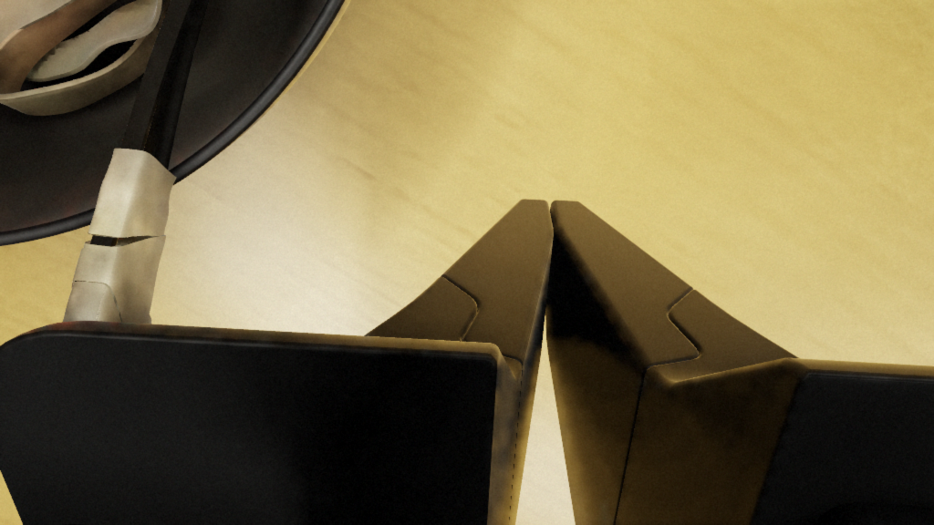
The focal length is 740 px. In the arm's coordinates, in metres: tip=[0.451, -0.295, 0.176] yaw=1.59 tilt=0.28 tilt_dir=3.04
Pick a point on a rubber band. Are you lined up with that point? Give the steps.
Rubber band: at (115, 24)
Where the gripper would land: (515, 160)
Error right in the picture ≈ -0.088 m
Error up in the picture ≈ 0.030 m
Picture right, in the arm's axes = (cos(yaw), sin(yaw)) = (cos(1.59), sin(1.59)) = (-0.019, 1.000)
Picture up, in the arm's axes = (-sin(yaw), cos(yaw)) = (-1.000, -0.019)
Move = error right × picture right + error up × picture up = -0.088 × (-0.019, 1.000) + 0.030 × (-1.000, -0.019) = (-0.028, -0.089) m
Target = tip + move = (0.451, -0.295) + (-0.028, -0.089) = (0.423, -0.384) m
Distance to move = √((-0.028)² + (-0.089)²) = 0.093 m
Lined up (within 0.02 m)? 0.093 ≥ 0.02, so no
